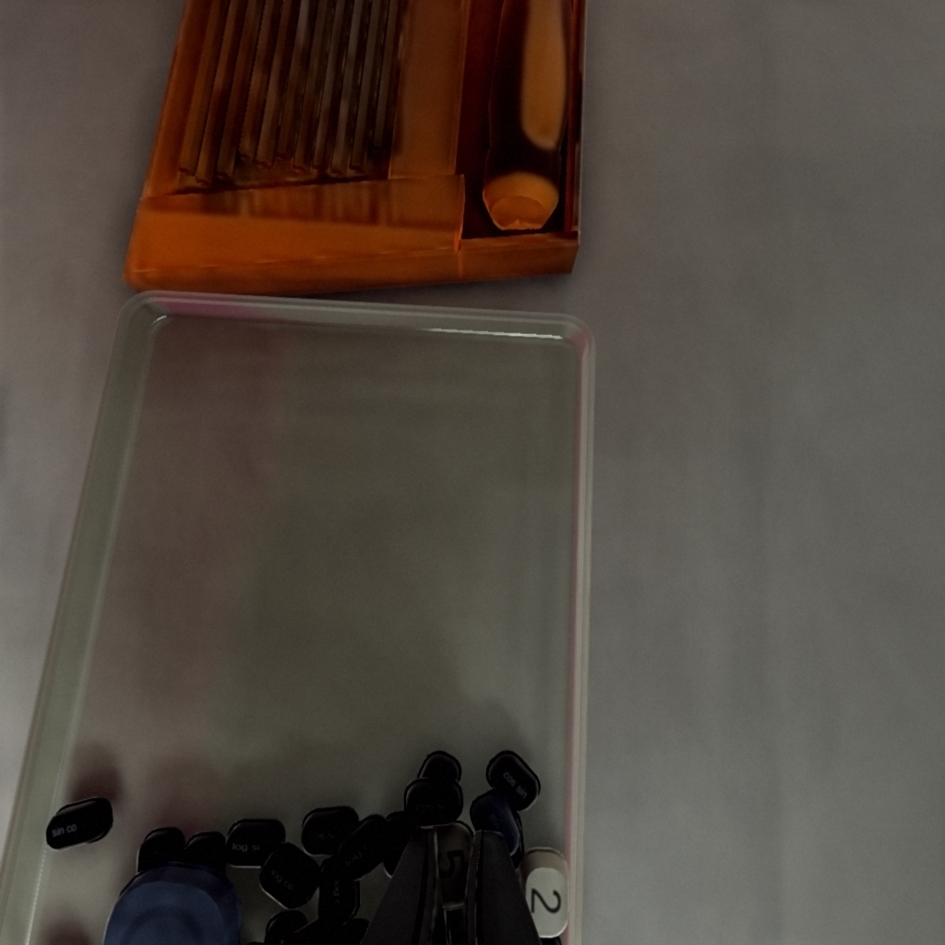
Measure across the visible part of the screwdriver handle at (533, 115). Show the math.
Real span: about 1.6 cm
Opposite edges: (488, 113), (567, 118)
Span in pixels = sqrt((567 - 488)^2 + (118 - 113)^2) = 79 px
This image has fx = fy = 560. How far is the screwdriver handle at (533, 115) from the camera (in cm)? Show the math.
Depth = focal length * real span / span in pixels = 560 * 1.6 / 79 = 11.3 cm
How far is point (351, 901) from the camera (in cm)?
8.7
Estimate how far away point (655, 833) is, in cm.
9.4
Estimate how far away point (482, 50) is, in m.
0.123
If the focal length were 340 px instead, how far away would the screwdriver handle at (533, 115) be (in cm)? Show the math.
Depth = focal length * real span / span in pixels = 340 * 1.6 / 79 = 6.9 cm
